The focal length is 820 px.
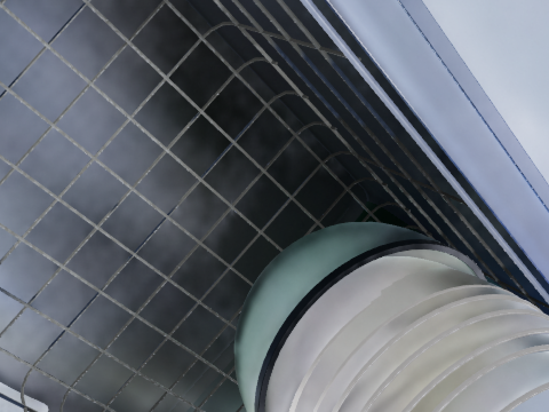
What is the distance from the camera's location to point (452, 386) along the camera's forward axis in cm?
29.4

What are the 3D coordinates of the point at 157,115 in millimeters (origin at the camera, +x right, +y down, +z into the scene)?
(-68, -53, 479)

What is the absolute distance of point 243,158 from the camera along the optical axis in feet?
1.702

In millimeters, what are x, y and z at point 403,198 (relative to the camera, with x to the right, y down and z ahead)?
(78, -4, 497)

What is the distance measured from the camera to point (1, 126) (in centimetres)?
44.0

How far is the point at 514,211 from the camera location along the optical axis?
333 mm

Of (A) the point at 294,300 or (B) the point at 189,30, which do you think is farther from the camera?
(B) the point at 189,30

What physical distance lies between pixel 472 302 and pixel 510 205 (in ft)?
0.138

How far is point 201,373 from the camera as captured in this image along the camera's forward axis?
1.878 ft

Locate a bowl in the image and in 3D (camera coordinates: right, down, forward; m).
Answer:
(456, 322), at (0.069, 0.044, 0.313)

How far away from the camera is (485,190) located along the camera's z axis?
1.050 ft

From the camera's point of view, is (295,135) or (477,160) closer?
(477,160)

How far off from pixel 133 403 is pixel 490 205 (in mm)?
321

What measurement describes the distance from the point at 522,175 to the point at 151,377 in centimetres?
31.6

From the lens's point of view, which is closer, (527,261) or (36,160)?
(527,261)

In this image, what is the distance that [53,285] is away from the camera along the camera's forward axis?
1.611 feet

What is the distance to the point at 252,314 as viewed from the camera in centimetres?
37.7

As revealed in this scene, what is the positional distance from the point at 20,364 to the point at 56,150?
138 mm
